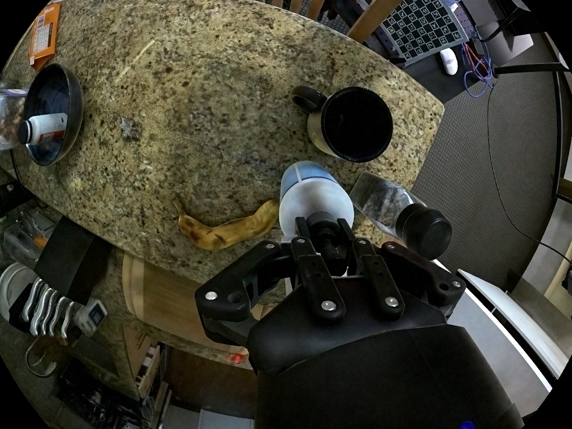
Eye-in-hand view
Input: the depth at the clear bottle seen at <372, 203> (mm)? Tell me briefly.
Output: Roughly 259 millimetres.
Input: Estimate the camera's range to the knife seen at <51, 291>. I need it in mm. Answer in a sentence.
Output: The camera is 265 millimetres from the knife seen at <51, 291>.
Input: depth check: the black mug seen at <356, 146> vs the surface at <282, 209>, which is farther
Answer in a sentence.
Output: The black mug seen at <356, 146> is more distant.
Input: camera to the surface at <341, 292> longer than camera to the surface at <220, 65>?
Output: No.
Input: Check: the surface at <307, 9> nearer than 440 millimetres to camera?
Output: No.
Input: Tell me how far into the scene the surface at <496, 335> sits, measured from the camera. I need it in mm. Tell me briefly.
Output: Approximately 667 millimetres.
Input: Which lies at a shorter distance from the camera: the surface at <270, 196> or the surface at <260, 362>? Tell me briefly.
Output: Going with the surface at <260, 362>.
